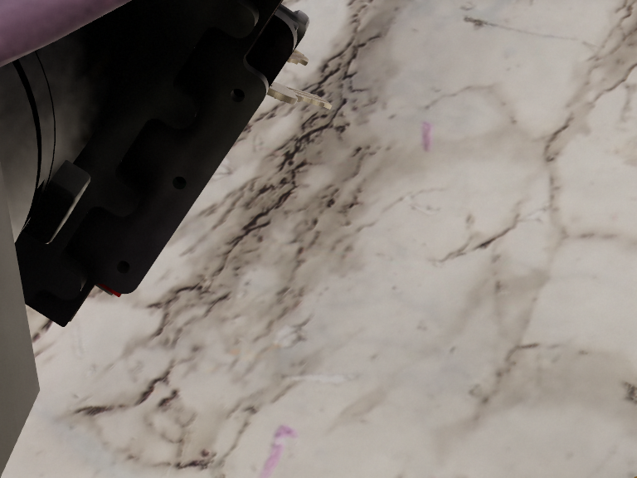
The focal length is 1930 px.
Seen from the camera, which is farther off, the spot at pixel (328, 193) or the keys at (286, 96)? Answer in JSON.
Answer: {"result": "spot at pixel (328, 193)"}
Seen from the camera, which is farther off, the spot at pixel (177, 165) or the spot at pixel (361, 275)? Answer in JSON.
Answer: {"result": "spot at pixel (361, 275)"}
Seen from the camera, which is farther off, the spot at pixel (185, 126) or the spot at pixel (17, 163)? Answer in JSON.
Answer: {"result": "spot at pixel (185, 126)"}
Seen from the camera, which is farther off, the spot at pixel (69, 285) or the spot at pixel (405, 122)? Answer in JSON.
Answer: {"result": "spot at pixel (405, 122)"}
How far does the spot at pixel (328, 193) sit from the keys at (286, 96) (mm)? Answer in JSON.
Answer: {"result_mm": 142}
